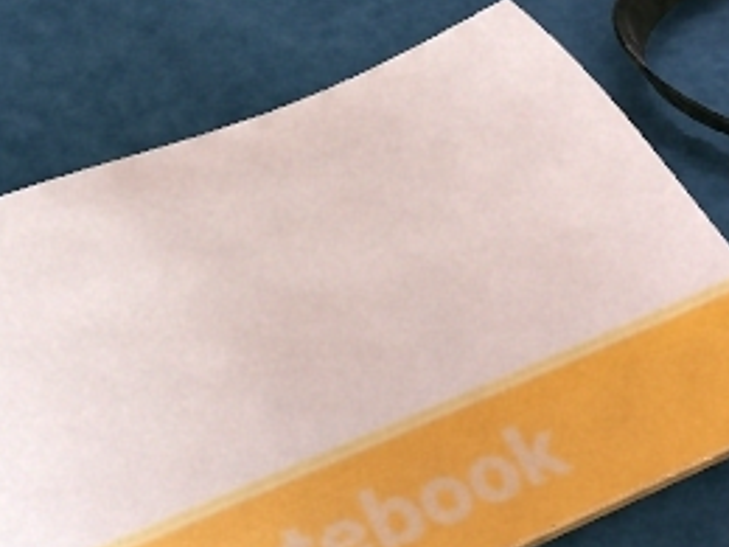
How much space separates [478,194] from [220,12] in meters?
0.138

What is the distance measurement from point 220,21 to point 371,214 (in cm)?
12.8

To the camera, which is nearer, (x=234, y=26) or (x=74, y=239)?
(x=74, y=239)

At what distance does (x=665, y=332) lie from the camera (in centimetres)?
56.5

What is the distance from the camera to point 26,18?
68.8 cm

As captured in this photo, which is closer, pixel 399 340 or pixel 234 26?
pixel 399 340

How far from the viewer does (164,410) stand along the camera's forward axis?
535mm

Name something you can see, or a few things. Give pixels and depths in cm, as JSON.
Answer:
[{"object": "notebook", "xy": [284, 352], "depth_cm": 55.0}]

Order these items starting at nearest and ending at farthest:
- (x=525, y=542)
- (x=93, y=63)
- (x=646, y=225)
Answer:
(x=525, y=542) → (x=646, y=225) → (x=93, y=63)

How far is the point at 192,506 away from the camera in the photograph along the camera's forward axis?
1.702 ft

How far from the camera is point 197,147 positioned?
60.6 cm

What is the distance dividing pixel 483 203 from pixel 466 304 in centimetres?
3.5

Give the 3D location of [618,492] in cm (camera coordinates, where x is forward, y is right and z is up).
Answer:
(52.8, 5.9, -5.1)

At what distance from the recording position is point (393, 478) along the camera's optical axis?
529mm

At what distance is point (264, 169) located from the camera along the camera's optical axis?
0.596m

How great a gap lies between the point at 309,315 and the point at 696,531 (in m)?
0.108

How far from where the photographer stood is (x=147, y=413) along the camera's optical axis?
53.4 cm

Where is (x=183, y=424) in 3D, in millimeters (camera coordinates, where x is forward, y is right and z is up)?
(533, -43, -36)
